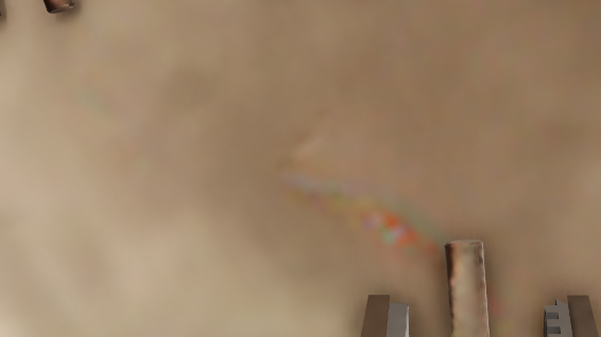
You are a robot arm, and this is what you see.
Measured sideways from the fingers, the position of pixel [426, 93] is 0.9cm left.
The Euclidean distance from the gripper fingertips to pixel [26, 10] is 9.1cm.
The approach depth from the fingertips to pixel [426, 93] is about 2.0cm.
The approach depth from the fingertips to pixel [516, 52] is about 2.2cm.
Laterally, pixel [516, 52] lies away from the gripper tips by 0.6cm right.
